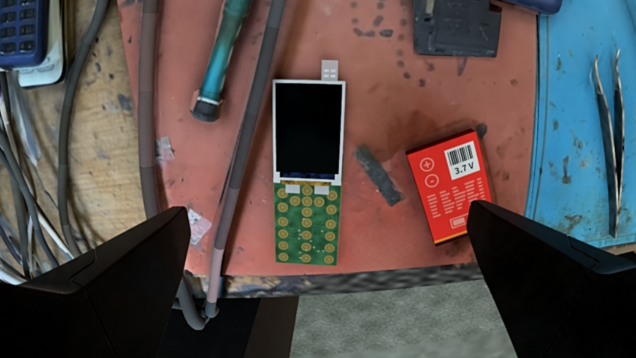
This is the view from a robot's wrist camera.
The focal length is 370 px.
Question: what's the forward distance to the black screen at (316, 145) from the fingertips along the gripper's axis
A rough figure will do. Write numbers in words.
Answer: Seven centimetres.

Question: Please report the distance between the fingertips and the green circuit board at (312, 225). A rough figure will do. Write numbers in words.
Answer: Eight centimetres.

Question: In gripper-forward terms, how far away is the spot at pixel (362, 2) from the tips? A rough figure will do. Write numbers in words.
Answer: Seven centimetres.

